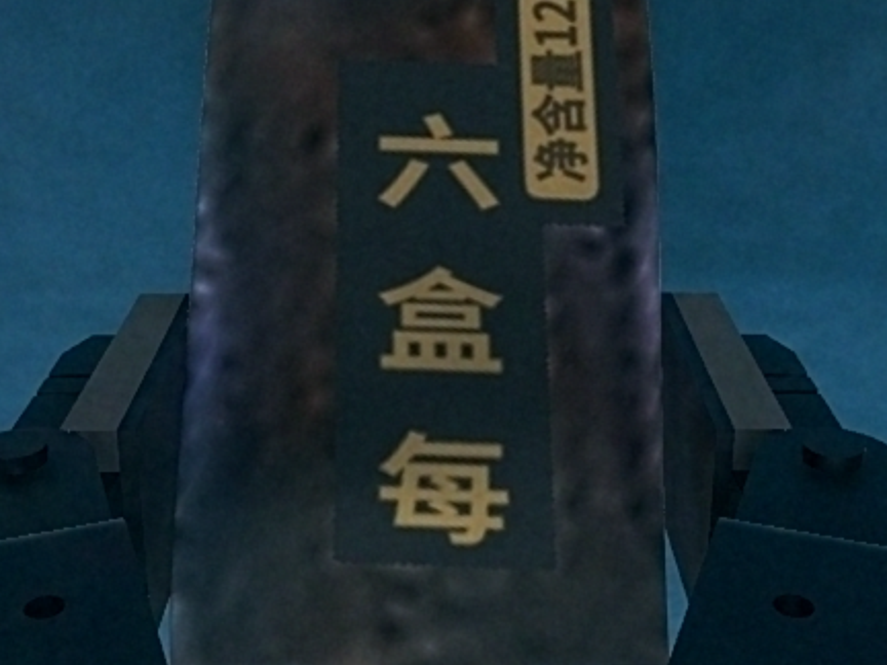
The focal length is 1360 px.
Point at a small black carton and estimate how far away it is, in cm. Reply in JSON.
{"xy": [497, 126], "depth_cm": 14.8}
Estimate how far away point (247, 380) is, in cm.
14.0
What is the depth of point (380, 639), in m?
0.132
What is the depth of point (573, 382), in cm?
14.0
